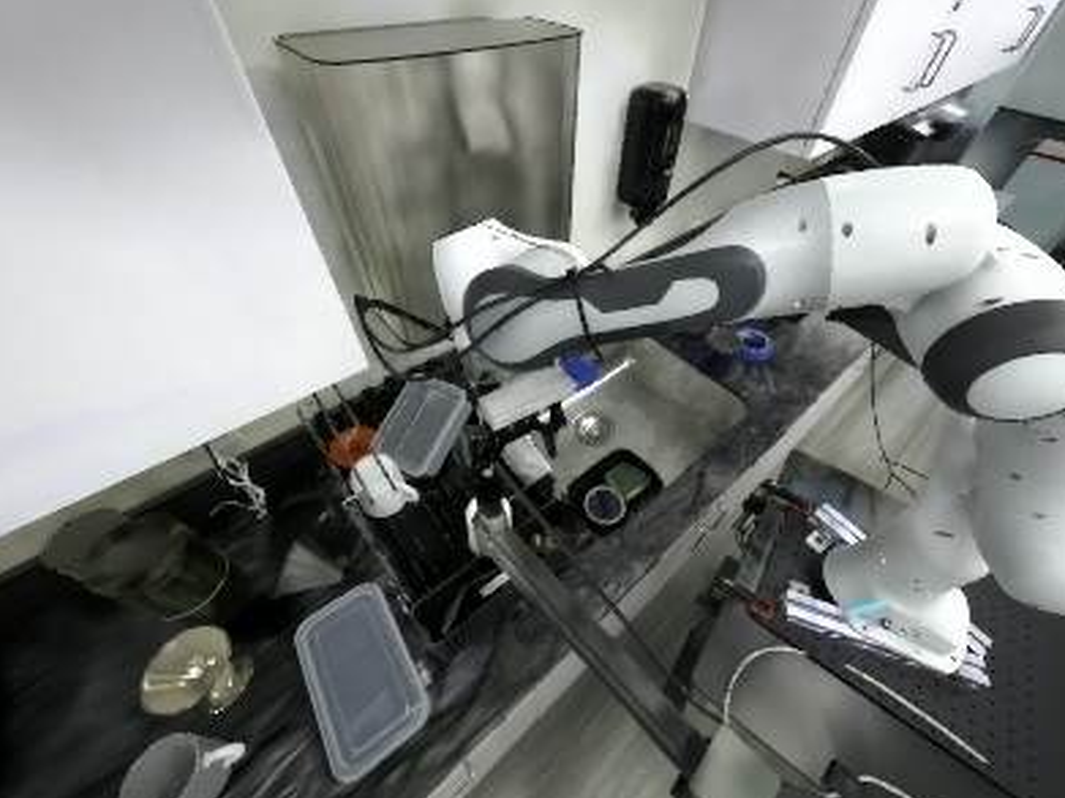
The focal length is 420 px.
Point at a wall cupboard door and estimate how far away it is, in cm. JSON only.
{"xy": [872, 64], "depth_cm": 82.8}
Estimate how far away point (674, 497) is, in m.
0.86
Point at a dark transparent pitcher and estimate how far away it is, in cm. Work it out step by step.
Pixel: (156, 556)
Endpoints: (153, 615), (187, 528)
Span in pixels = sqrt((187 - 153)^2 + (615 - 528)^2) = 93 px
Real span: about 12.9 cm
Distance from the camera = focal length * real span / span in pixels = 420 * 12.9 / 93 = 58.3 cm
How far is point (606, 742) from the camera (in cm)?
127.3
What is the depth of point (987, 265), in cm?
33.2
